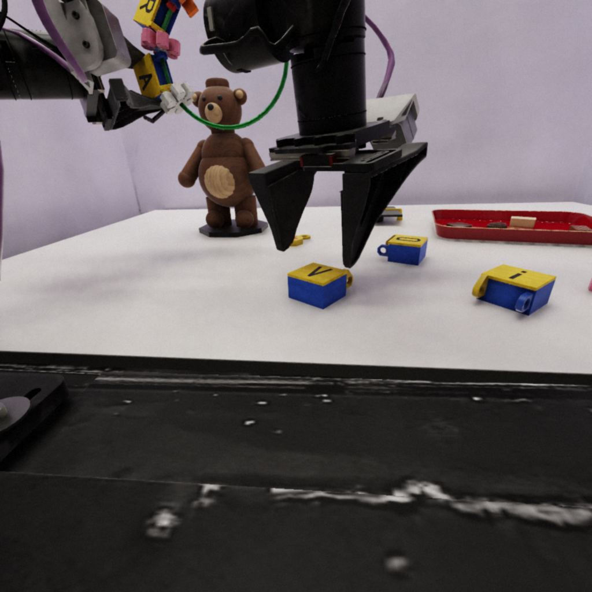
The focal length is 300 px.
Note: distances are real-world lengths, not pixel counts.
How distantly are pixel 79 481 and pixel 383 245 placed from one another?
1.185 feet

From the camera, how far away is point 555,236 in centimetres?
42.4

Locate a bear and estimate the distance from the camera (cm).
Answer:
[225,181], 51.0 cm

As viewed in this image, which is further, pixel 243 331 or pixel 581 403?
pixel 243 331

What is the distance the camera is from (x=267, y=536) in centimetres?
11.0

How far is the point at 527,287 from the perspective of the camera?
0.246 metres

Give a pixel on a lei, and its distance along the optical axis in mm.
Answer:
(156,26), 361 mm

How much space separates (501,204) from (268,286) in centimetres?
74.1

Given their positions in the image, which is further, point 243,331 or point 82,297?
point 82,297

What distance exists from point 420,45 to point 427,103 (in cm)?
11.8

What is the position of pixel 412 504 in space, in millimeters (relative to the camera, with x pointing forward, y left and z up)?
(118, -45, -81)

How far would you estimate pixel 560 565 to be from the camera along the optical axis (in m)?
0.099

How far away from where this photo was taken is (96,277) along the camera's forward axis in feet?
1.236

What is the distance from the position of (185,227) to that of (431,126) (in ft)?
2.109

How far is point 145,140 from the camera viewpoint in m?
0.821

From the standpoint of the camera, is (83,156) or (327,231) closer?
(327,231)

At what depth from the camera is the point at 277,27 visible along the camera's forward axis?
229 mm

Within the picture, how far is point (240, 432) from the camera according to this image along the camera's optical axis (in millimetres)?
158

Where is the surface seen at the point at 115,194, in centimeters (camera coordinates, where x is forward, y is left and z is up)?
(78.8, 47.0, 26.4)
